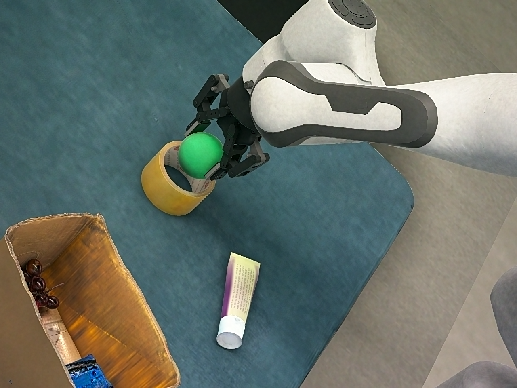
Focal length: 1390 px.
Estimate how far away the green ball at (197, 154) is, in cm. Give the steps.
Physical size ≈ 6.3 cm
Edge pixels: (184, 171), (214, 135)
Size in the image = √((214 - 184)² + (171 - 135)²) = 47 px
Depth = focal length × physical size / size in the image = 1390 × 6.3 / 47 = 186.3 cm
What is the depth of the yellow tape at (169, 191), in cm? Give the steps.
Physical size ≈ 9.0 cm
Edge pixels: (153, 157), (197, 204)
Size in the image = √((197 - 153)² + (204 - 157)²) = 64 px
Depth = focal length × physical size / size in the image = 1390 × 9.0 / 64 = 195.5 cm
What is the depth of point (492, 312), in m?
3.37
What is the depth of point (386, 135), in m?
1.50
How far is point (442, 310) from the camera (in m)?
3.28
